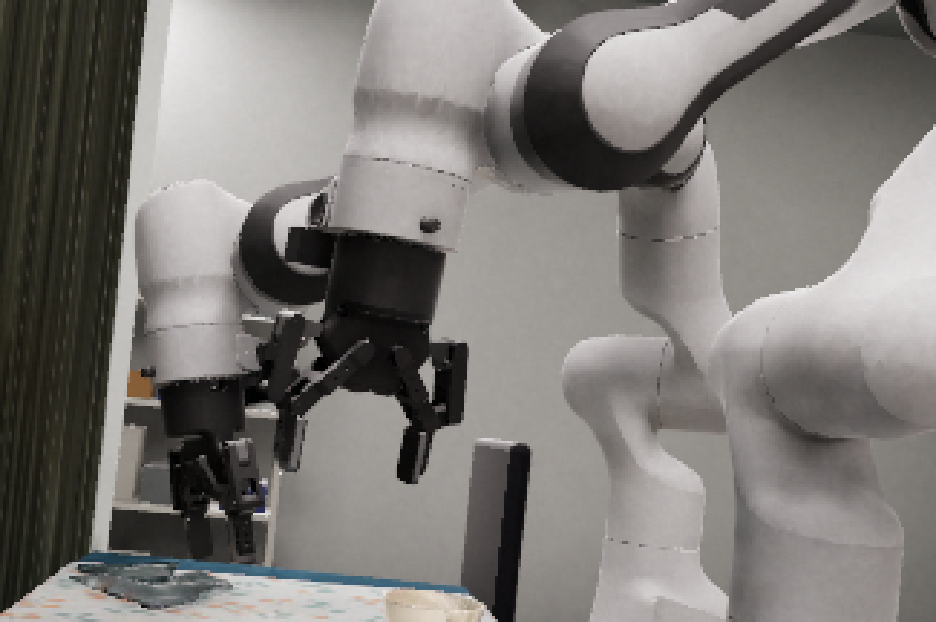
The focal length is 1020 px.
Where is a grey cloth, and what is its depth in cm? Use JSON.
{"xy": [139, 583], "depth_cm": 129.5}
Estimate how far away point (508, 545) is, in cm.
224.6
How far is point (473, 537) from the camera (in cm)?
253.3
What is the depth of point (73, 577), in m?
1.366
